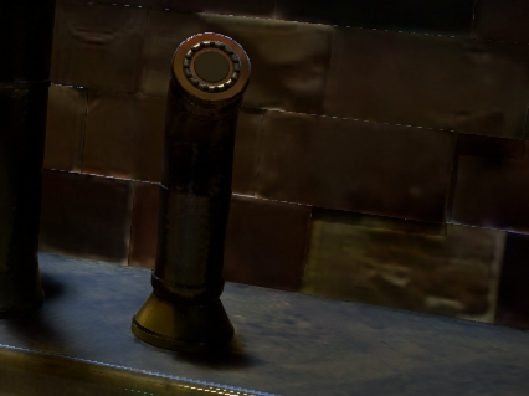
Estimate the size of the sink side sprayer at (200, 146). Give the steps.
Actual span ≈ 12.1 cm
Opposite edges: (181, 302), (215, 33)
Span in pixels = √((215 − 181)² + (302 − 33)²) = 271 px
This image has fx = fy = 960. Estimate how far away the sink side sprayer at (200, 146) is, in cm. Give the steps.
Distance = focal length × actual span ÷ span in pixels = 960 × 12.1 ÷ 271 = 42.9 cm
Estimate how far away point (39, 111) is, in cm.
44.2
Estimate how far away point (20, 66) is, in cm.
43.0
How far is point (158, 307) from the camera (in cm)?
43.2
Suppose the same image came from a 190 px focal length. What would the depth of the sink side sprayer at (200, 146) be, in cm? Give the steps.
Distance = focal length × actual span ÷ span in pixels = 190 × 12.1 ÷ 271 = 8.5 cm
